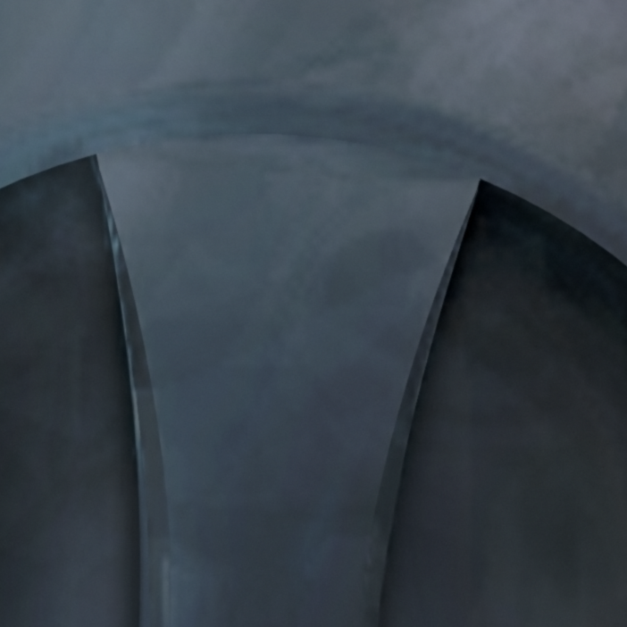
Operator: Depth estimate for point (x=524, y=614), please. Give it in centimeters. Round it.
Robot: 15 centimeters
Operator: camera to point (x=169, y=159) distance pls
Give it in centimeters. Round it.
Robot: 13 centimeters
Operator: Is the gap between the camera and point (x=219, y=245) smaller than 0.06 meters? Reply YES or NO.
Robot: NO
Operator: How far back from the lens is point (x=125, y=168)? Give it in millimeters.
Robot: 126 millimeters
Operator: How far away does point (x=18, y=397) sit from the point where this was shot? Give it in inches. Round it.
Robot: 6 inches
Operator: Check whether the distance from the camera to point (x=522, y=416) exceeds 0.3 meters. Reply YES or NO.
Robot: NO
